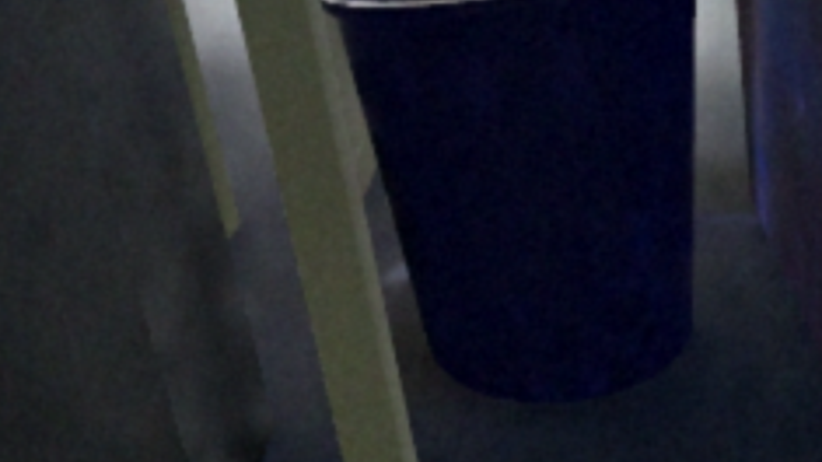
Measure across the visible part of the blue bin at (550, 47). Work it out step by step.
Physical size ≈ 20.9 cm
Edge pixels: (375, 159), (696, 159)
Size in pixels = 696 − 375 = 321 px
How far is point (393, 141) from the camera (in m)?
0.683
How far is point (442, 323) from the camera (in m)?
0.733
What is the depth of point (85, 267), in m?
0.562
